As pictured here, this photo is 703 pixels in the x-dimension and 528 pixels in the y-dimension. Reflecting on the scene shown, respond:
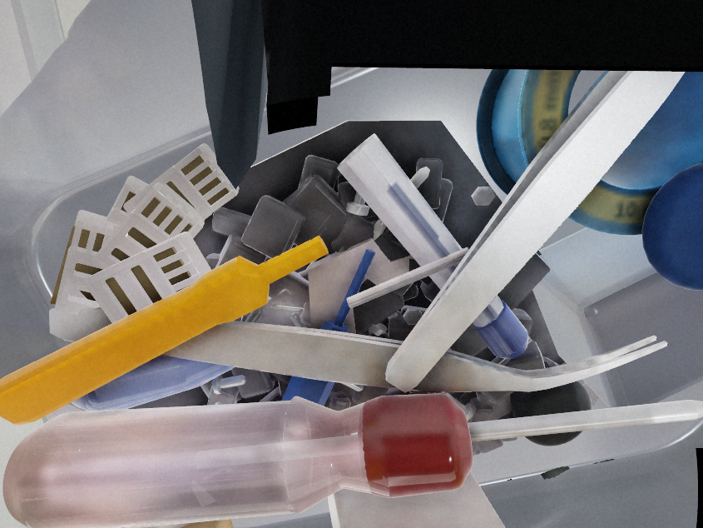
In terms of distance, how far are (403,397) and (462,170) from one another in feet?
0.16

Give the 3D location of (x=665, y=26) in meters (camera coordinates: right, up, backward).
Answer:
(0.012, 0.009, -0.018)

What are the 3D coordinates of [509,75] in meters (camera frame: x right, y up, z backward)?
(0.031, 0.037, -0.089)

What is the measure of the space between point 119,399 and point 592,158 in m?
0.10

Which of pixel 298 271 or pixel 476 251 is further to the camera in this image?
pixel 298 271

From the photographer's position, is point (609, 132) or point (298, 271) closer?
point (609, 132)

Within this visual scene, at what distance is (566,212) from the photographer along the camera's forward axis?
67mm

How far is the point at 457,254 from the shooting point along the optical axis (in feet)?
0.27

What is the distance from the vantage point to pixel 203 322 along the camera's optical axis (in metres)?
0.08

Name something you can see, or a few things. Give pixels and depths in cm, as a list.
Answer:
- glue pen (420, 237): 8.1 cm
- tweezers (607, 117): 6.3 cm
- pale pink screwdriver handle (220, 455): 7.4 cm

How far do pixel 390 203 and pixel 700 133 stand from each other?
5.4 cm

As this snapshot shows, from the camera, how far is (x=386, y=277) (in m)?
0.09

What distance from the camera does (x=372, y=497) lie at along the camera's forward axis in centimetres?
9.9

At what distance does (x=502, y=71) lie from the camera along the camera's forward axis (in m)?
0.09

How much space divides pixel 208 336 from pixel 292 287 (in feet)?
0.06

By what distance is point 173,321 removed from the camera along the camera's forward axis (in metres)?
0.08

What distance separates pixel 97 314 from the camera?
0.09 m
